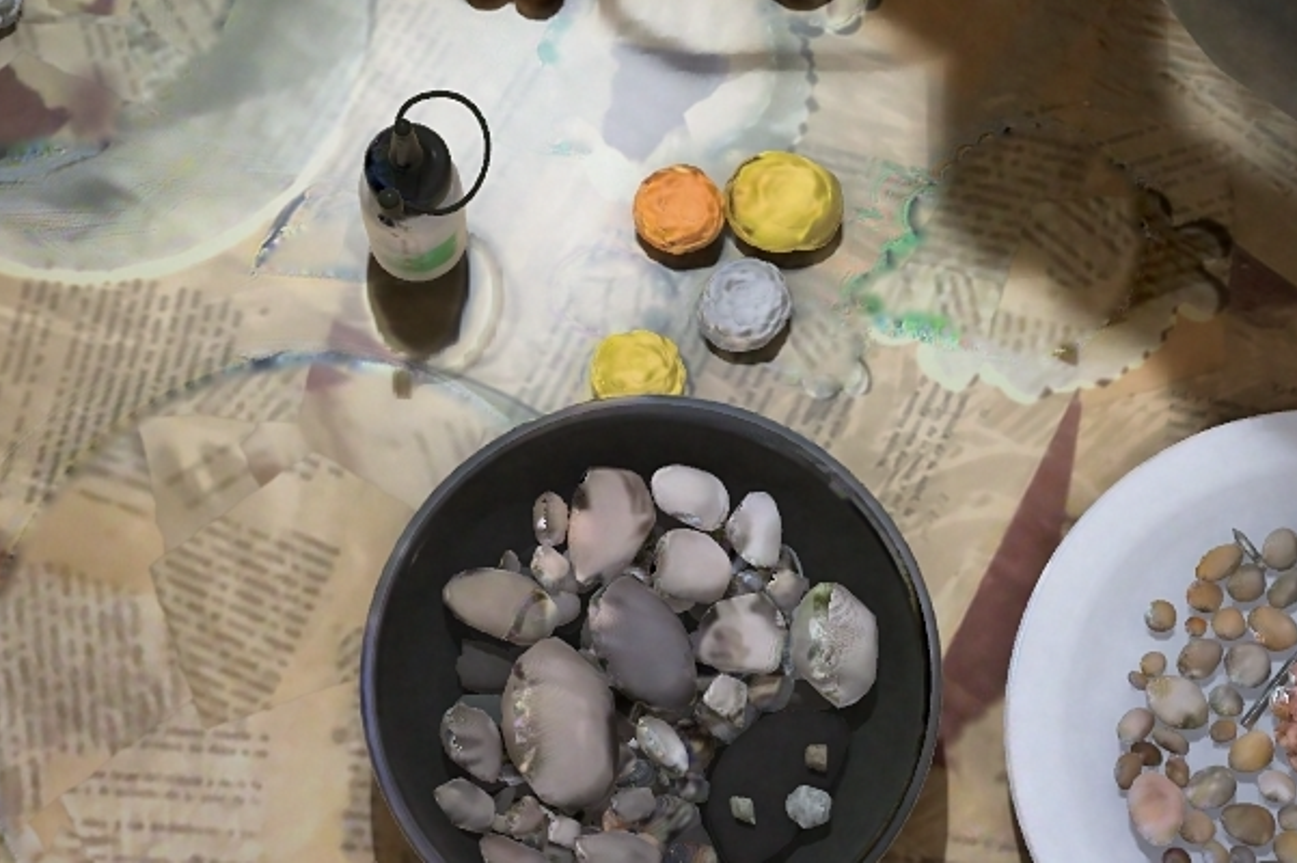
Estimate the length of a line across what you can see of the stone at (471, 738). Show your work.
Physical size ≈ 1.9 cm
Edges: (443, 718), (500, 759)
Size in pixels = √((500 - 443)² + (759 - 718)²) = 70 px
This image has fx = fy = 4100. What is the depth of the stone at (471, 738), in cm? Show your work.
Depth = focal length × physical size / size in pixels = 4100 × 1.9 / 70 = 111.3 cm
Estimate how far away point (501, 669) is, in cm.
111.0
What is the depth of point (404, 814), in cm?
106.7
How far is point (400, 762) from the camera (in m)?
1.083
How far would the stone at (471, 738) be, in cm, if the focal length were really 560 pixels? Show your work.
Depth = focal length × physical size / size in pixels = 560 × 1.9 / 70 = 15.2 cm
